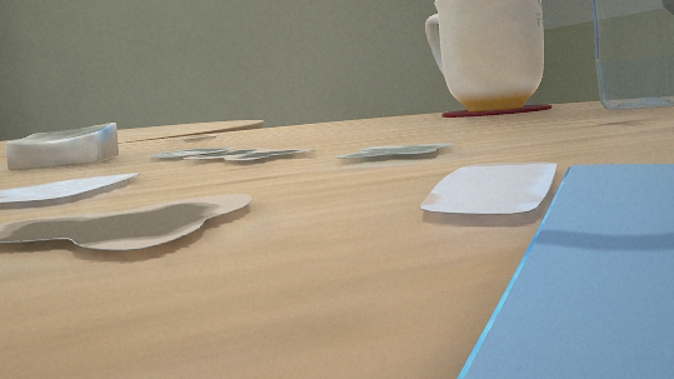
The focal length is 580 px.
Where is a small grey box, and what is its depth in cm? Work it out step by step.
Pixel: (51, 150)
Opposite edges: (6, 156), (117, 140)
Apparent span = sqrt((117 - 6)^2 + (156 - 140)^2) = 112 px
Actual span ≈ 7.2 cm
Distance = focal length * actual span / apparent span = 580 * 7.2 / 112 = 37.3 cm
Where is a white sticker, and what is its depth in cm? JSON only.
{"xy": [520, 188], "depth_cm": 13.5}
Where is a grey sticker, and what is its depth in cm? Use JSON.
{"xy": [364, 153], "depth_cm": 25.2}
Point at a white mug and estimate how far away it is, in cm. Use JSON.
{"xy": [508, 70], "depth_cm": 48.6}
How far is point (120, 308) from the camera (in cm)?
8.5
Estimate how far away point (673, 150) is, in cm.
18.9
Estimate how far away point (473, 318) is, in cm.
6.9
